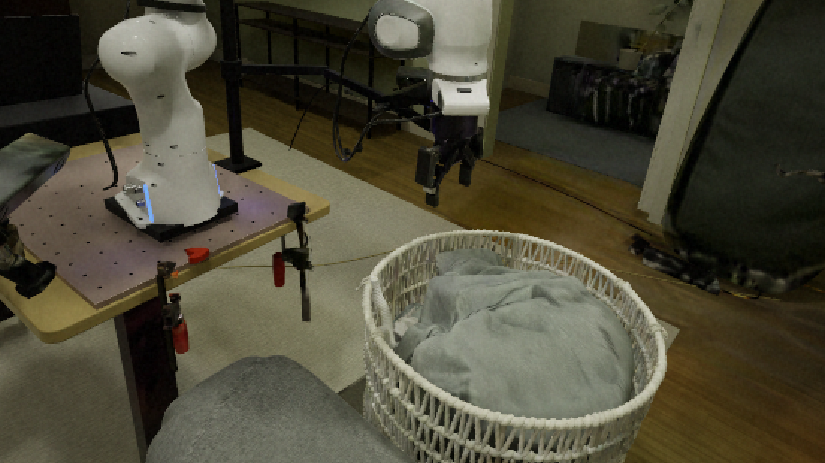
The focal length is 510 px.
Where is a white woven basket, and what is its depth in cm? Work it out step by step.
Location: (649, 333)
Opposite edges: (363, 348), (664, 348)
Span in the image = 664 - 363 = 301 px
Physical span ≈ 51.0 cm
Distance from the camera = focal length * physical span / span in the image = 510 * 51.0 / 301 = 86.4 cm
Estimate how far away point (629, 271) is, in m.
2.416
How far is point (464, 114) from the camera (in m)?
0.702
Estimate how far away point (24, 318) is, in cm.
79.5
